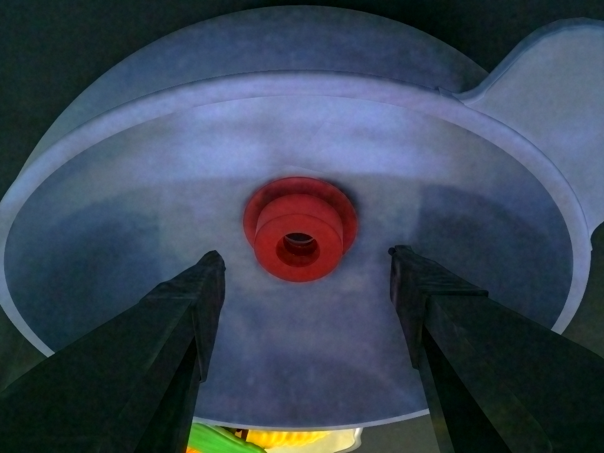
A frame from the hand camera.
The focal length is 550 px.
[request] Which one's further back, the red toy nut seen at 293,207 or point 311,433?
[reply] Point 311,433.
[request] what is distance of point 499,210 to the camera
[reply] Approx. 136 millimeters.
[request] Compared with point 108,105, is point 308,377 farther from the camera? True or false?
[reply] True.
